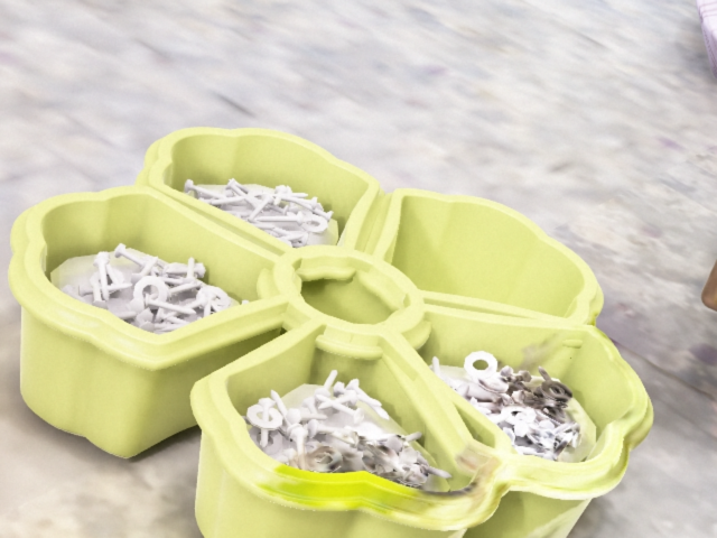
- depth to the point at (493, 221) (m): 0.637
- the point at (305, 250) depth (from camera) (m): 0.564
- the point at (346, 176) depth (m): 0.629
- depth reading for the point at (520, 156) (m): 0.823
- the point at (369, 154) range from camera (m): 0.776
- spatial distance the point at (369, 154) to the point at (520, 156) (m): 0.093
